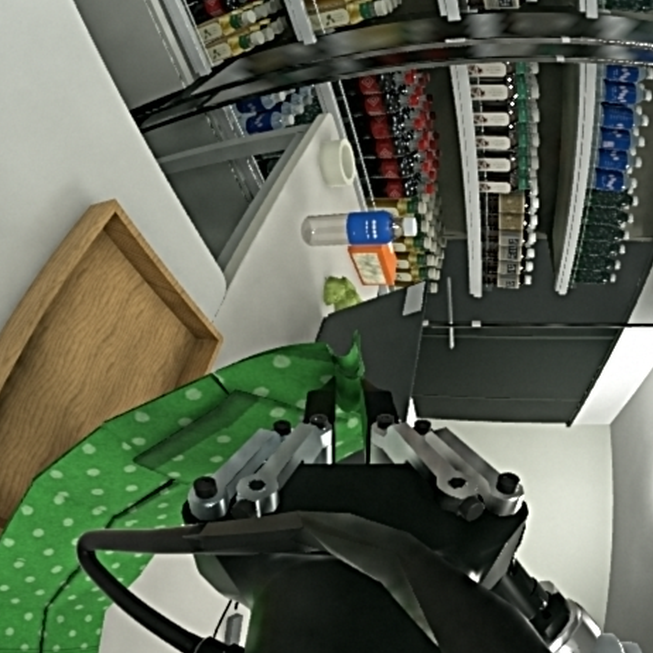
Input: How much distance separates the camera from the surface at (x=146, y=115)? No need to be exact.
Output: 91 centimeters
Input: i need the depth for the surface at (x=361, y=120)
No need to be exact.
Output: 97 centimeters
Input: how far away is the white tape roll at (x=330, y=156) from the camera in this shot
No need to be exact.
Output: 77 centimeters
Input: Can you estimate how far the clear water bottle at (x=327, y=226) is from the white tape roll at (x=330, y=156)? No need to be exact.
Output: 19 centimeters
